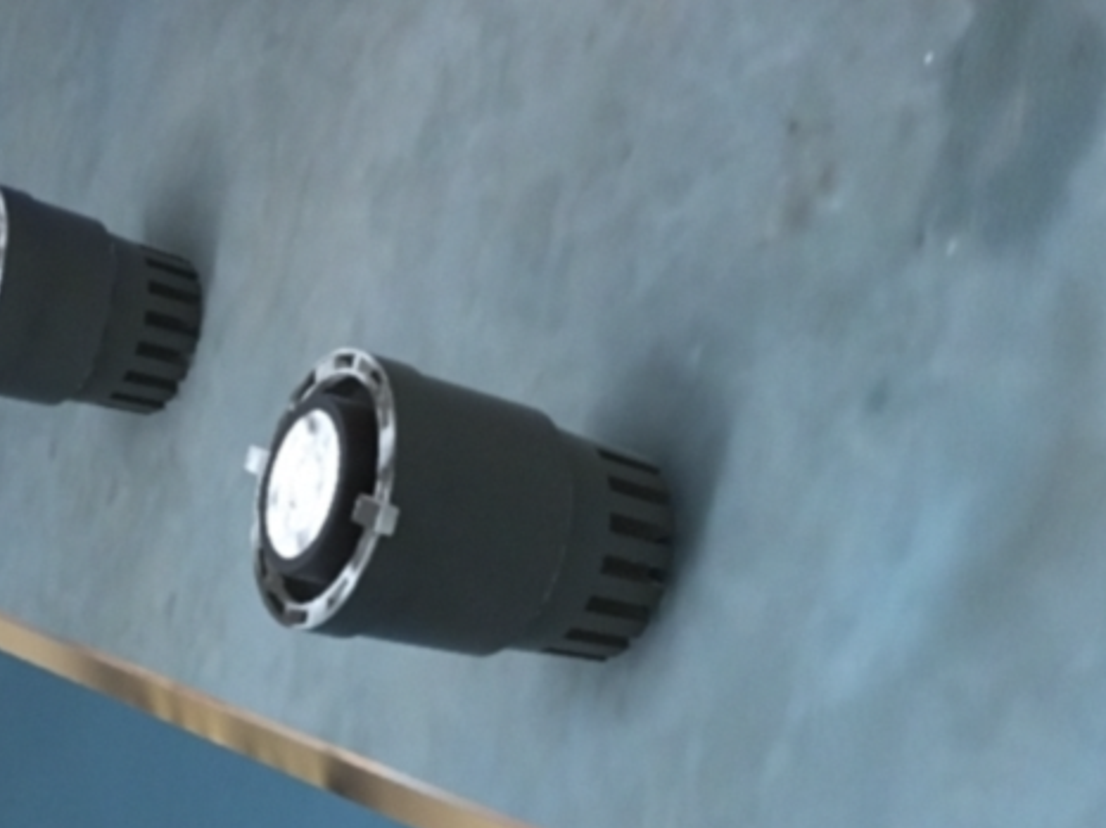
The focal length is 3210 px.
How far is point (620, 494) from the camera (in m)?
0.73
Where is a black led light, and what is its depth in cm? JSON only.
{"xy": [371, 544], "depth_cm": 68.5}
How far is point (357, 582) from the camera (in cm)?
68.9
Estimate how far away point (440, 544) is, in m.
0.69
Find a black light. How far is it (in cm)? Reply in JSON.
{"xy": [1, 302], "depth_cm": 93.4}
